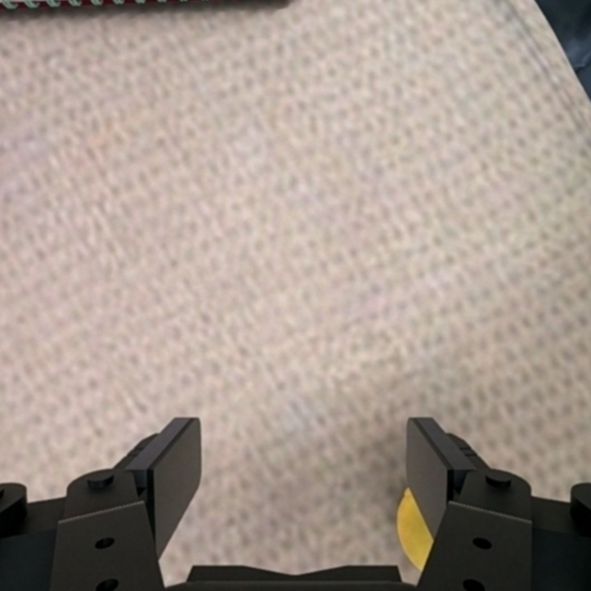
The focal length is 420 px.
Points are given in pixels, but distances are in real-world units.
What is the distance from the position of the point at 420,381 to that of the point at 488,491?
0.13 metres

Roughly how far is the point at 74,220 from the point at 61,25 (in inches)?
4.06

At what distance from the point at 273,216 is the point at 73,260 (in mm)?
102

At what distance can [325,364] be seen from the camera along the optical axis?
0.20 meters

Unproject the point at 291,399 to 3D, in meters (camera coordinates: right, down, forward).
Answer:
(-0.002, 0.051, 0.204)

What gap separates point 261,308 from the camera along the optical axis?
0.21m

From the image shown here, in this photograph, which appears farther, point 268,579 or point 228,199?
point 228,199

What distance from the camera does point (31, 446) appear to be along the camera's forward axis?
0.21 m

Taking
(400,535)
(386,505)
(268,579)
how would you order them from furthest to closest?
(386,505) > (400,535) > (268,579)

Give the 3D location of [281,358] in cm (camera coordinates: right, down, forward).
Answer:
(-0.7, 3.1, 20.6)

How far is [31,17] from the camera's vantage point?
226 mm

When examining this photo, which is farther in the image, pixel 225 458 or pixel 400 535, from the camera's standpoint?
pixel 225 458

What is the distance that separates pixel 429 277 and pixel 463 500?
0.14m

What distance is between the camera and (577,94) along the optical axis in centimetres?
21.4

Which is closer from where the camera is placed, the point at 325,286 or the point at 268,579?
the point at 268,579

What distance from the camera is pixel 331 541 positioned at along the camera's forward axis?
19.7 cm

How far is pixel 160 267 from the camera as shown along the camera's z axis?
0.695 feet

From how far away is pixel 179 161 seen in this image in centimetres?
21.6

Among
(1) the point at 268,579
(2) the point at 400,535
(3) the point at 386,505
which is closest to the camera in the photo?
(1) the point at 268,579

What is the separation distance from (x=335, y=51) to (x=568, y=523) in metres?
0.22

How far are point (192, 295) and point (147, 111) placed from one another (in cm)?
9.8

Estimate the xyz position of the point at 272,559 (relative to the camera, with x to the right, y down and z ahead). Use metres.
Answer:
(-0.011, 0.126, 0.198)

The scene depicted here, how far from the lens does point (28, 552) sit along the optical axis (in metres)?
0.08
